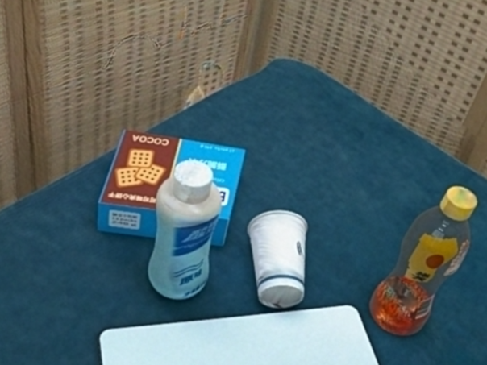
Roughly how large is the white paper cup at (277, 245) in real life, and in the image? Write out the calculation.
Actual span ≈ 11.4 cm
Edge pixels: (277, 210), (277, 307)
Apparent span = 307 − 210 = 97 px
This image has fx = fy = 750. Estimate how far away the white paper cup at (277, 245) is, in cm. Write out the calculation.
Depth = focal length × actual span / apparent span = 750 × 11.4 / 97 = 88.1 cm
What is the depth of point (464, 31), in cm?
131.3
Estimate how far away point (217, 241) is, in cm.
92.1
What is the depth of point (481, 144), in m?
1.410
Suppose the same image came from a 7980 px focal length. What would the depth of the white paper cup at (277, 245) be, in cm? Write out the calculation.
Depth = focal length × actual span / apparent span = 7980 × 11.4 / 97 = 937.9 cm
